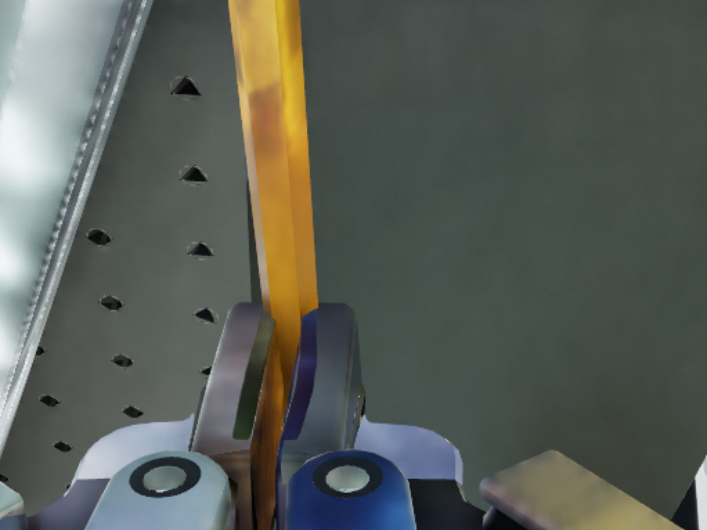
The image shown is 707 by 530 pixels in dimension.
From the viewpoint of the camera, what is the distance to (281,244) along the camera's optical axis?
0.429 ft

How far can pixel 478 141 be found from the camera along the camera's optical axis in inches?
9.64

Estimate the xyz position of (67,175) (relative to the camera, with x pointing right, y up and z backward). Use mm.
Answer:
(-51, 16, -194)

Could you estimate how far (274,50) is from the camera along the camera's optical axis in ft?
0.36

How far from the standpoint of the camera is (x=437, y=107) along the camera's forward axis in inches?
9.41

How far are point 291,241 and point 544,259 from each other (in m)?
0.15

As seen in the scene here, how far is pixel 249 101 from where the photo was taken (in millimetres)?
116

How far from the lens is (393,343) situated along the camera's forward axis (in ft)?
1.00

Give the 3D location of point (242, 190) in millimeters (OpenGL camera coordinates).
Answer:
(-25, 17, -248)

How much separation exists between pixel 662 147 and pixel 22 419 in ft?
0.69

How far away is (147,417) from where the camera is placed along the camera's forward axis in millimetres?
325

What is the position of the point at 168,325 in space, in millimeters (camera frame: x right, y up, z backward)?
(-49, -16, -290)

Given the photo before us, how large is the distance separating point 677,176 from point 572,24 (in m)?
0.05

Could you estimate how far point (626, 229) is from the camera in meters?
0.26

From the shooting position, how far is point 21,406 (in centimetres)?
33.0

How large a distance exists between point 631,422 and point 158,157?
0.529ft

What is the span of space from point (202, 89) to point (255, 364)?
11.2 centimetres
